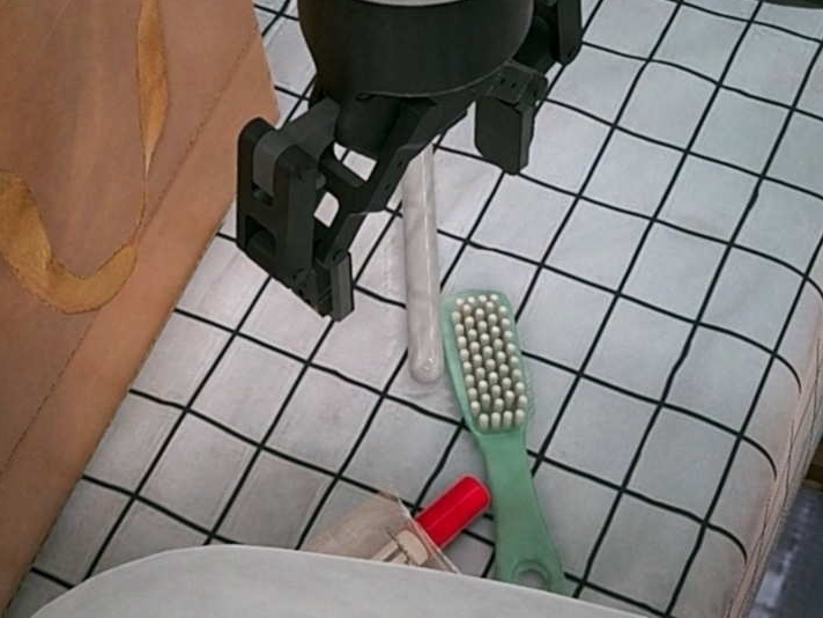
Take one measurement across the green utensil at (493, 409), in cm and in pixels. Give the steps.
Real span: about 13.3 cm
Edge pixels: (470, 289), (526, 570)
Apparent span = sqrt((526 - 470)^2 + (570 - 289)^2) = 287 px
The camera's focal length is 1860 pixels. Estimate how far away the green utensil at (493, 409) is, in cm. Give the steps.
Distance = focal length * real span / apparent span = 1860 * 13.3 / 287 = 86.2 cm
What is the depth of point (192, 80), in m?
0.829
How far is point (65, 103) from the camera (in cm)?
68.3
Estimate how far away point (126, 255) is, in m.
0.702
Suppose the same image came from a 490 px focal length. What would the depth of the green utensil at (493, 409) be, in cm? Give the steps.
Distance = focal length * real span / apparent span = 490 * 13.3 / 287 = 22.7 cm
